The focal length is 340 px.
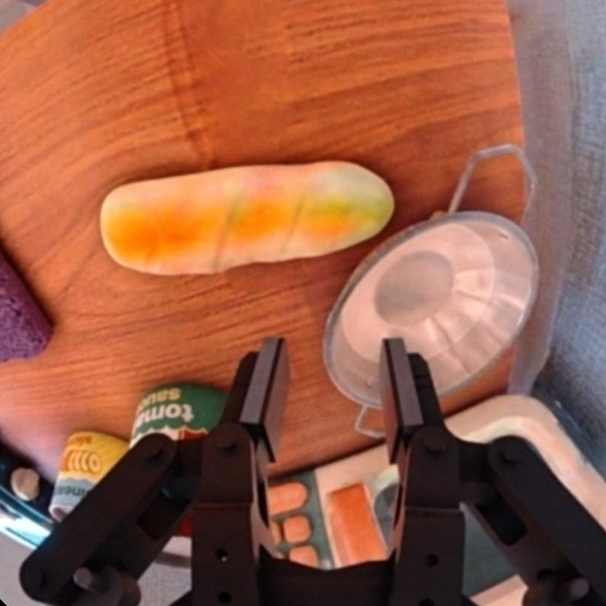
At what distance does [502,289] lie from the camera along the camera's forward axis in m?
0.142

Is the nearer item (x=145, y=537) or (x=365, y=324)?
(x=145, y=537)

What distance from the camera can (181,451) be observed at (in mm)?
82

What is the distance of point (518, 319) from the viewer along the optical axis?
0.138 m

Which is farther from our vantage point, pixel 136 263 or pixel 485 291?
pixel 485 291

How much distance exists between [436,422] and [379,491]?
0.507 feet

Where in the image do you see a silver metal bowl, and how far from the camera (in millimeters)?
[469, 299], 155 millimeters

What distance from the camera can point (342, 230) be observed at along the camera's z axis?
103 millimetres

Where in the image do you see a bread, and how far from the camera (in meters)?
(336, 193), 0.098 meters

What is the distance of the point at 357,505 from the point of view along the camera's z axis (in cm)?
18.2

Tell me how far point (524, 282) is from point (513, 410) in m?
0.124

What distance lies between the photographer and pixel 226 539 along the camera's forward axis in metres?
0.054

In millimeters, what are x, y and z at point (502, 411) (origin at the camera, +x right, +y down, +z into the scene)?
(136, 83, 205)

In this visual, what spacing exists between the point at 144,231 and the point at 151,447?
0.061 m

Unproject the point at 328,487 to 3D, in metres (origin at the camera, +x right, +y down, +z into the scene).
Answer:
(0.013, 0.127, 0.211)

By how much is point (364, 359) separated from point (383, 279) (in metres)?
0.039

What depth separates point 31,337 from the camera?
0.124 m

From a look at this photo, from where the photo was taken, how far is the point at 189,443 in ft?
0.275
